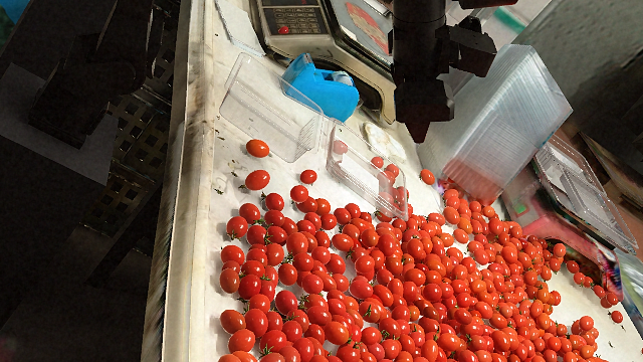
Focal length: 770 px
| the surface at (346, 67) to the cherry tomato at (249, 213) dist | 0.58 m |
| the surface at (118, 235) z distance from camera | 1.83 m |
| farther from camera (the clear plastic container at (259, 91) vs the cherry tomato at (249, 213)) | the clear plastic container |
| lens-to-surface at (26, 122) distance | 0.84 m |
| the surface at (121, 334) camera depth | 1.84 m |
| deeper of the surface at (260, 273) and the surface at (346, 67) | the surface at (346, 67) |
